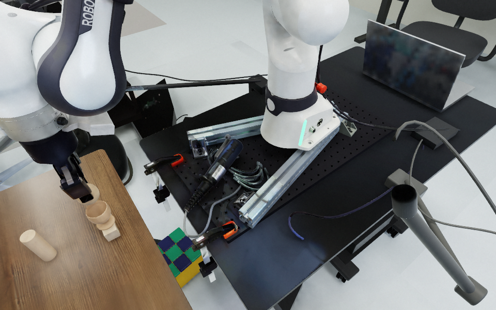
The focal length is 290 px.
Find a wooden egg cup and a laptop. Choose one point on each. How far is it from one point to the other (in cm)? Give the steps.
Wooden egg cup: pixel (94, 211), depth ≈ 66.1 cm
Laptop: pixel (420, 72), depth ≈ 89.9 cm
Offset in the image plane ≈ 95.8 cm
Depth offset = 89.9 - 66.1 = 23.8 cm
Distance = √(offset in the image plane² + depth offset²) = √(95.8² + 23.8²) = 98.7 cm
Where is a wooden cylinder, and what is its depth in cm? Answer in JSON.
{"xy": [35, 238], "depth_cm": 59.7}
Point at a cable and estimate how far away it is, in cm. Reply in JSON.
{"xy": [363, 206], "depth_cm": 63.7}
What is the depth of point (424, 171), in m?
0.773
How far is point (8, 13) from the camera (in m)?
0.359
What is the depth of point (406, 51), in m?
0.891
